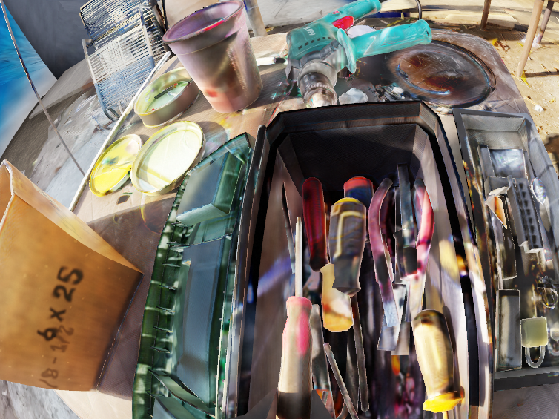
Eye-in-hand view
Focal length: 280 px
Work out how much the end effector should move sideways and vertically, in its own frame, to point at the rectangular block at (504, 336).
Right: 171 millimeters, down: 27 millimeters.
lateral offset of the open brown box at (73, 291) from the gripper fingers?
Left: 230 millimeters.
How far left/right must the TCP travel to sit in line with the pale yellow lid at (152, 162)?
Left: 244 millimeters.
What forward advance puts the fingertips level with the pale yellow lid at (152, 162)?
260 millimeters.
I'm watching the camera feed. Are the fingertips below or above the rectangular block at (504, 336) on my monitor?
Below.
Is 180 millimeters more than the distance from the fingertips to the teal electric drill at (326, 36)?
No.
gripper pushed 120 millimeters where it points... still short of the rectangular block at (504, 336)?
No.
